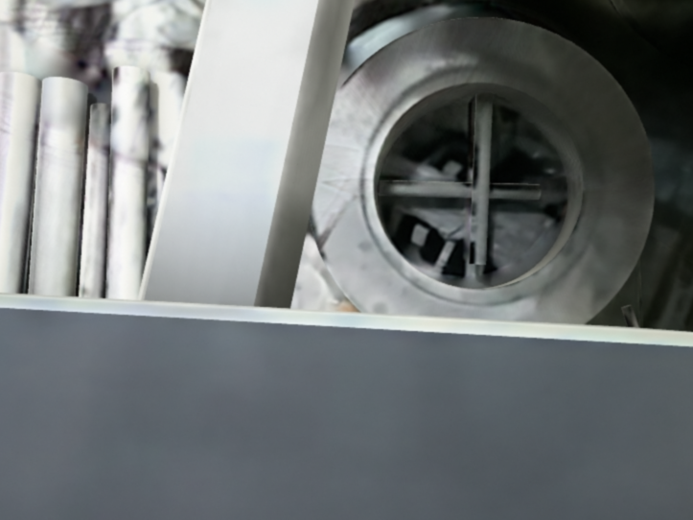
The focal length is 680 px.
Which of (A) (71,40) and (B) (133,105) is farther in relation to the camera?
(A) (71,40)

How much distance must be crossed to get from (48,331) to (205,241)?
0.07m

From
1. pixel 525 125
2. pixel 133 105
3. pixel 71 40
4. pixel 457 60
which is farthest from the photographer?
pixel 71 40

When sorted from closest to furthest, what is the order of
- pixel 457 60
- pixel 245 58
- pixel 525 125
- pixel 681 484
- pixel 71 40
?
pixel 681 484, pixel 245 58, pixel 457 60, pixel 525 125, pixel 71 40

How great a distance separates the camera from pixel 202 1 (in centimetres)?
100.5

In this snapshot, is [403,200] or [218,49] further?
[403,200]

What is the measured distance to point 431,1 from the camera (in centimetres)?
97.3

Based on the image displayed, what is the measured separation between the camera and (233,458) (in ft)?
0.34

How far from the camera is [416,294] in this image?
801mm

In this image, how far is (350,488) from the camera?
0.339 ft

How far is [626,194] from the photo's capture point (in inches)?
31.05

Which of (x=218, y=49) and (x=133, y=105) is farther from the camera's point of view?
(x=133, y=105)

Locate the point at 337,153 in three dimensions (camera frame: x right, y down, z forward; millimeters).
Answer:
(-10, -127, 821)

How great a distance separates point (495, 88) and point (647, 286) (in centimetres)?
34.0

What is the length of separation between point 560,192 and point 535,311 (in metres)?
0.17

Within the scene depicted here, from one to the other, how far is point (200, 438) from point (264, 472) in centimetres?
1.1

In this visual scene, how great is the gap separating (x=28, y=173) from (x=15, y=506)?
951 mm

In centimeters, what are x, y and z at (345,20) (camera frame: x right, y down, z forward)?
(0.0, -7.1, 20.5)

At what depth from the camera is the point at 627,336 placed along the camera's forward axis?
103 millimetres

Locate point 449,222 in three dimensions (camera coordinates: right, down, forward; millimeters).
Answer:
(131, -48, 876)

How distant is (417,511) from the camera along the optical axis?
0.335ft

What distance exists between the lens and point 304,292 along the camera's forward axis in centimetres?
96.1
